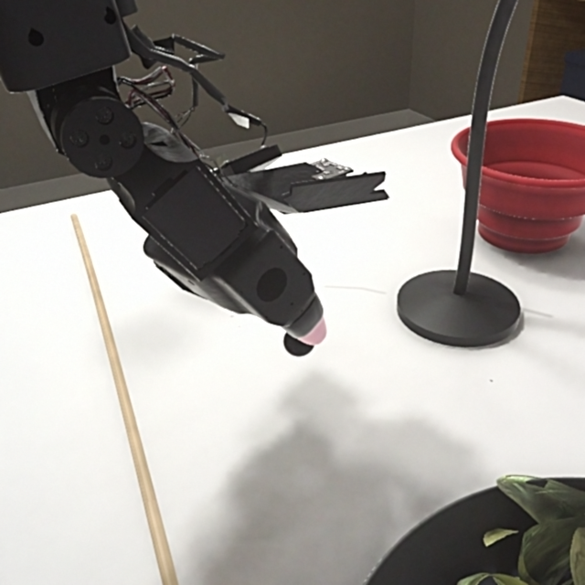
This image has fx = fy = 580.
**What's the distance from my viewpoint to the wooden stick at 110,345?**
Approx. 15.2 inches.

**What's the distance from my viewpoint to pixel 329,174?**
Approx. 10.7 inches.

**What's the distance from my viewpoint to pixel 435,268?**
Approx. 18.2 inches.

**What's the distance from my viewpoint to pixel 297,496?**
Approx. 11.4 inches.

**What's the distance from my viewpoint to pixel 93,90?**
Approx. 6.8 inches.

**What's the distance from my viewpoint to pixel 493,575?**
Approx. 9.4 inches.

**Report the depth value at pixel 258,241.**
Approx. 8.7 inches.

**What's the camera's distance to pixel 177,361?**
Approx. 15.1 inches.

